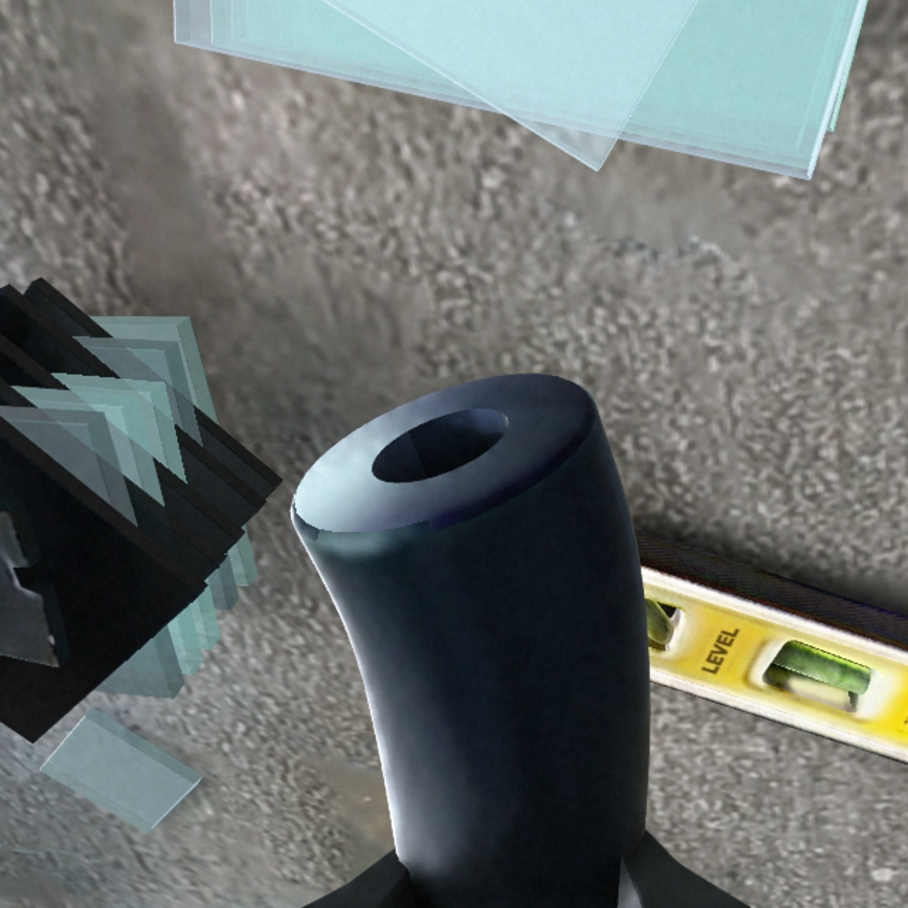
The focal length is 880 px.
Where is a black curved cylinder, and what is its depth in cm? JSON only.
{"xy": [463, 602], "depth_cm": 9.3}
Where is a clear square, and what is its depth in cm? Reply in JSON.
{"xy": [94, 457], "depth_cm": 22.1}
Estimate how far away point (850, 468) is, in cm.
25.7
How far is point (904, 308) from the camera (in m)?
0.232
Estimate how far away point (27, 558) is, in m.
0.227
